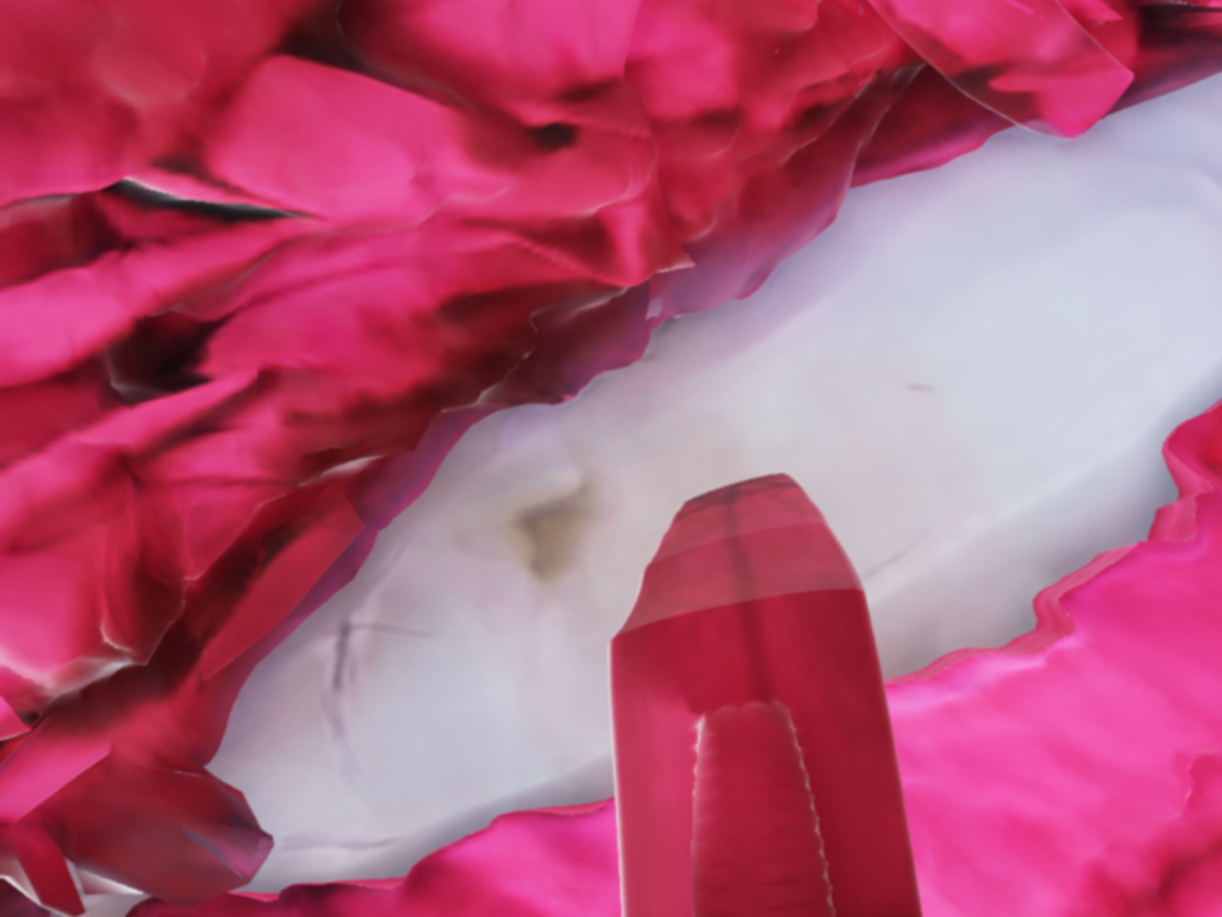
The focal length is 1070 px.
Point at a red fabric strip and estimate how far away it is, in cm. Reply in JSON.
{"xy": [781, 693], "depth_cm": 9.4}
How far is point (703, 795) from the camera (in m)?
0.08
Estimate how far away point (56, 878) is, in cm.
21.6
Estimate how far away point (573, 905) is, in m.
0.24
